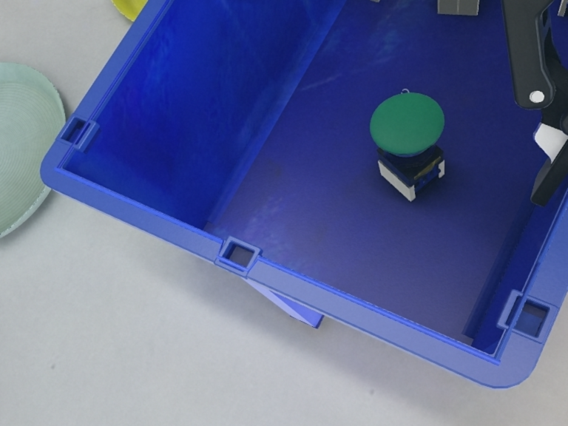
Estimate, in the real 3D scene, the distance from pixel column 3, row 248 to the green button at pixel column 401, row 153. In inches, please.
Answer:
Roughly 13.9 in in a straight line.
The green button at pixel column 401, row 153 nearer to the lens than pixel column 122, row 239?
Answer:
yes
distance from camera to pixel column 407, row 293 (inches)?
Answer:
It's about 14.7 in away.
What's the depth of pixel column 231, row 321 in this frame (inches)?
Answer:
It's about 16.4 in away.
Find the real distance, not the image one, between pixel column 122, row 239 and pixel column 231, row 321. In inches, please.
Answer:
Around 4.6 in, point to point.
